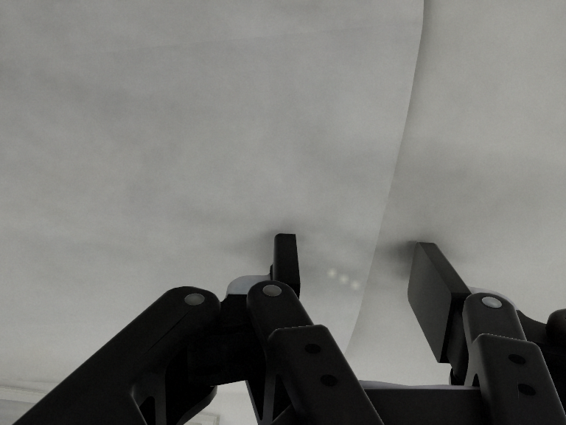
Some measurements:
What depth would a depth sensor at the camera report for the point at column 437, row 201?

about 161 mm

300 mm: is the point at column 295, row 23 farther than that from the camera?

nope

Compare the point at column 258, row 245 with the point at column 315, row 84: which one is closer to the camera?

the point at column 315, row 84

